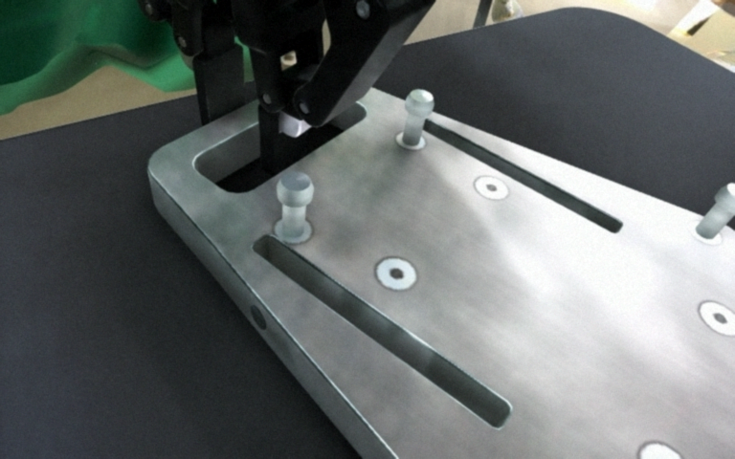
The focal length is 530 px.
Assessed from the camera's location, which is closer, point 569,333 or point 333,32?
point 333,32

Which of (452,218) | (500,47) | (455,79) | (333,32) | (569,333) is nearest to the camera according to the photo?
(333,32)

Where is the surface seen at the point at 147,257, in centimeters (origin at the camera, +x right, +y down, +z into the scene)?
(-8.5, 1.1, 20.4)

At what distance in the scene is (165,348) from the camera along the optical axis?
17.9 centimetres

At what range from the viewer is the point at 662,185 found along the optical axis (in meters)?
0.28

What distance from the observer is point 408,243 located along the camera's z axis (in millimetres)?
197

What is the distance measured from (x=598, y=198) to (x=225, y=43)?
0.17 m

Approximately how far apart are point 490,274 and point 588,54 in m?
0.26

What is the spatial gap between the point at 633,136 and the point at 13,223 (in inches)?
12.51

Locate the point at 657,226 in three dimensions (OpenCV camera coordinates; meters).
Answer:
(0.124, -0.001, 0.224)

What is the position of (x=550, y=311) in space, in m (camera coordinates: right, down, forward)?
(0.064, 0.029, 0.184)

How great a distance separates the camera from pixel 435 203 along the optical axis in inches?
8.45

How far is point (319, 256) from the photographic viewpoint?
0.19 m

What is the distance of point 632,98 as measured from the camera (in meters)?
0.34

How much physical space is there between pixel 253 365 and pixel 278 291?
0.093 ft

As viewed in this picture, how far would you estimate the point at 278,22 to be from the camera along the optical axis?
173 millimetres

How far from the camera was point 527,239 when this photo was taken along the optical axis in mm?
207

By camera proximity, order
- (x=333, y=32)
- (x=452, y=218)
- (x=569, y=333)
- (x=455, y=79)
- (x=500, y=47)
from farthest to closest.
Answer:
(x=500, y=47) → (x=455, y=79) → (x=452, y=218) → (x=569, y=333) → (x=333, y=32)

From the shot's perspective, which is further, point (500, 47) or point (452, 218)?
point (500, 47)

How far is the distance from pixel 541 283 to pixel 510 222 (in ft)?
0.10

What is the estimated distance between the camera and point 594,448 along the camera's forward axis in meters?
0.15

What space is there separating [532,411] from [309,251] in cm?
8.9

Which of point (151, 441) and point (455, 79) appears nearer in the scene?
point (151, 441)
